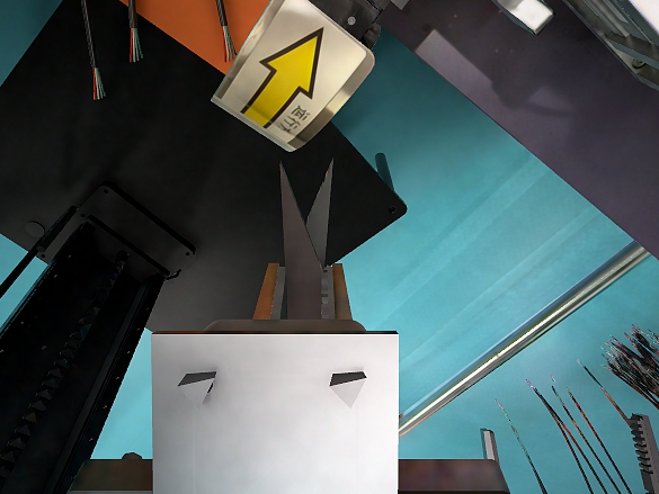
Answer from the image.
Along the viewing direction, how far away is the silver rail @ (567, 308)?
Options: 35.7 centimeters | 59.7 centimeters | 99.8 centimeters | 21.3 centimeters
99.8 centimeters
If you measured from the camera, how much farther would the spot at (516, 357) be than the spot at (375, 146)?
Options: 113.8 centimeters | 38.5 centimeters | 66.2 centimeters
38.5 centimeters
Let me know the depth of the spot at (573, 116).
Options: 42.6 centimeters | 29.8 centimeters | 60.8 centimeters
42.6 centimeters
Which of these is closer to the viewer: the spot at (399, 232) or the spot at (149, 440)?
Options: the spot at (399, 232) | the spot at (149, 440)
the spot at (399, 232)
